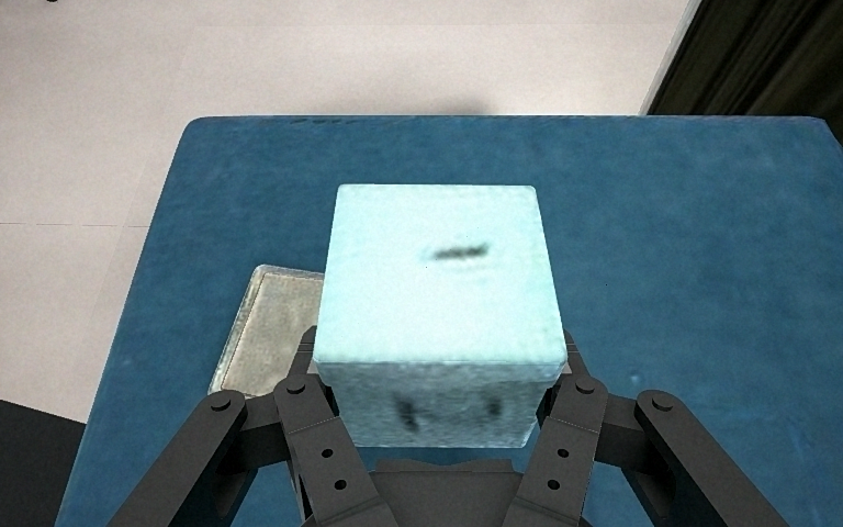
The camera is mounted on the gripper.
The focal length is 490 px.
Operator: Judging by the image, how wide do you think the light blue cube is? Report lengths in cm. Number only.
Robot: 6.7
